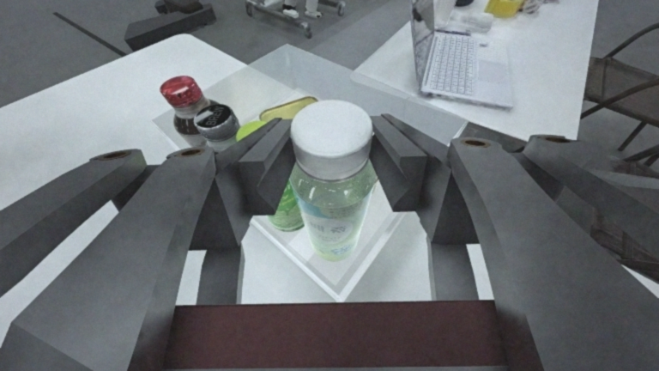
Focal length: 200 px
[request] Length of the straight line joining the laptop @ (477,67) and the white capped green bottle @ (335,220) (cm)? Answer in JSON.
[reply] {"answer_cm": 77}
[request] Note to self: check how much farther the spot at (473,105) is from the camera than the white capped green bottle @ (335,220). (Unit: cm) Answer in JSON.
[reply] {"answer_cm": 43}
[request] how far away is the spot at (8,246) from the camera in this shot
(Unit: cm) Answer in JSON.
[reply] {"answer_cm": 2}
